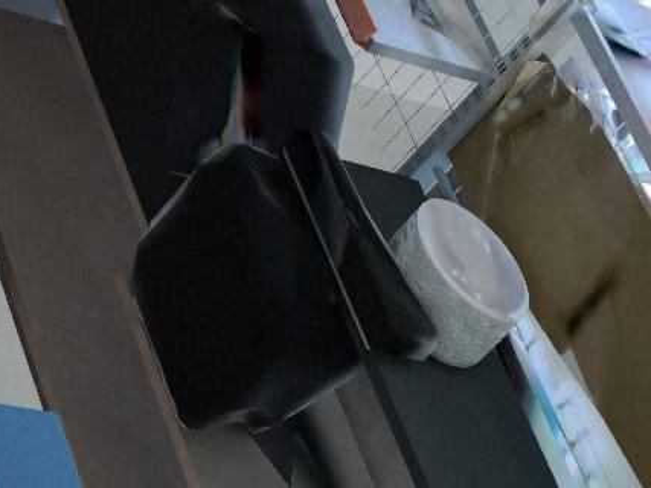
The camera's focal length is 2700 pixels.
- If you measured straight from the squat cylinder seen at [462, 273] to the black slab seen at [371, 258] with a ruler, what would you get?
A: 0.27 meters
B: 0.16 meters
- B
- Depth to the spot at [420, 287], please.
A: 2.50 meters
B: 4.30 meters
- B
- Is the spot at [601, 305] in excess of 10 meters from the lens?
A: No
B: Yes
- A
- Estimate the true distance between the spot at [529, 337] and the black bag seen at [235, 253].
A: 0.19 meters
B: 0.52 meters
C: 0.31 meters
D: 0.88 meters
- B
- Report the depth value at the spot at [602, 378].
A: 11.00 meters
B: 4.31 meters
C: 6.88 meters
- B
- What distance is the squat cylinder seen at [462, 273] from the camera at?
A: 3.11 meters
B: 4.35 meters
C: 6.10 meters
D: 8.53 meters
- B
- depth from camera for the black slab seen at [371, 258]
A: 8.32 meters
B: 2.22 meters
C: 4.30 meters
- C
